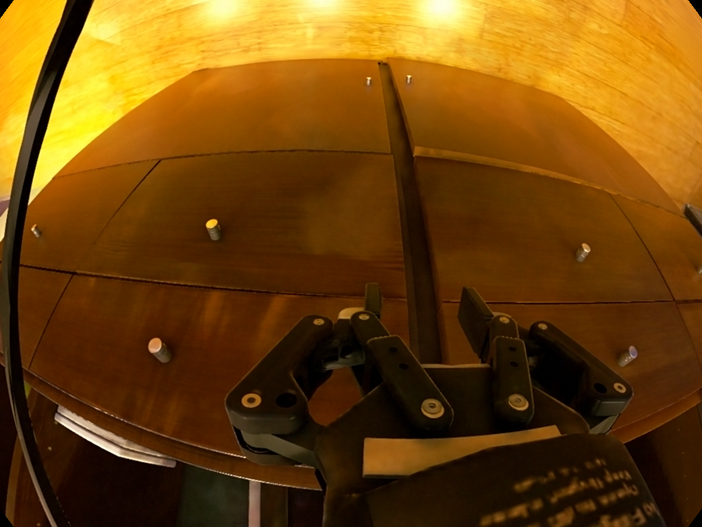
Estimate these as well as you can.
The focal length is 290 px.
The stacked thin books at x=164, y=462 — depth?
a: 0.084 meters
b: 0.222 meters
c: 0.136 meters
b

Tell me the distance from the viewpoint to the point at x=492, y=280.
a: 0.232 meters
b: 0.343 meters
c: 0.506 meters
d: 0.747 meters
a

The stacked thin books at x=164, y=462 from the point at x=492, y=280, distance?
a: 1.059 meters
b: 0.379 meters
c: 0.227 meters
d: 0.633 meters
b

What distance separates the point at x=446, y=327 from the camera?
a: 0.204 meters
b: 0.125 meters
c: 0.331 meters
a

